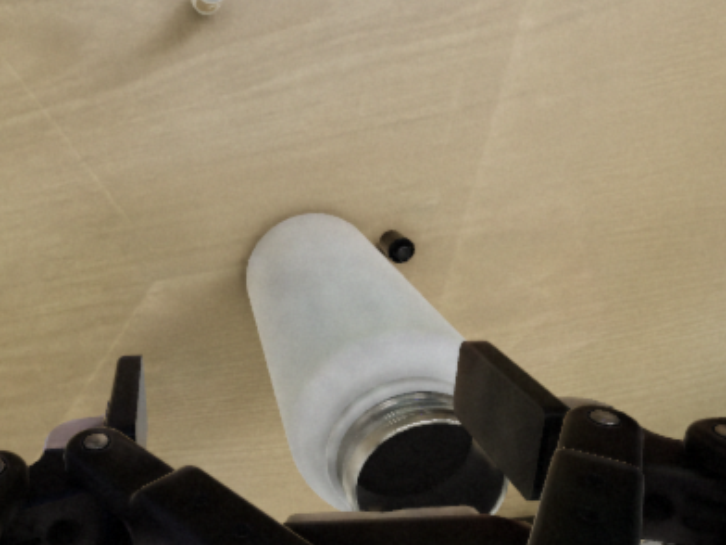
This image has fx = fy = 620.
Depth to point 532,6, please.
431 millimetres
Find the depth of point 530,258.
492 millimetres
What's the range from the camera to point 688,343?
552 millimetres
Which sits further from the lens, point 663,21 or point 723,438?
point 663,21
Which one's nearer, point 54,534 or point 630,138?
point 54,534
If I drew a straight line from point 530,258 to point 54,534, how long would it be?
427 millimetres
